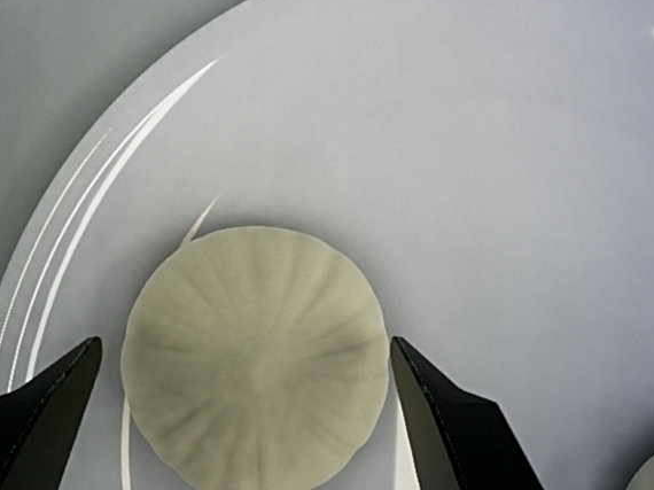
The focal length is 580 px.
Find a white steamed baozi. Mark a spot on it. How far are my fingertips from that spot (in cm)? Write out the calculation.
Where the fingertips would meet: pixel (246, 336), depth ~ 14.8 cm
White steamed baozi: pixel (273, 339), depth ~ 13.6 cm
Forward = object depth - fingertip depth = 13.6 - 14.8 = -1.2 cm
Right of the fingertips ~ 0.7 cm
Down from the fingertips ~ -0.2 cm
Straight-line distance = sqrt(forward**2 + right**2 + down**2) = sqrt((-1.2)**2 + 0.7**2 + (-0.2)**2) = 1.4 cm
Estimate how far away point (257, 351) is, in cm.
13.3
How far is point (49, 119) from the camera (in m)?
0.21
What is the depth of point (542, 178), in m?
0.20
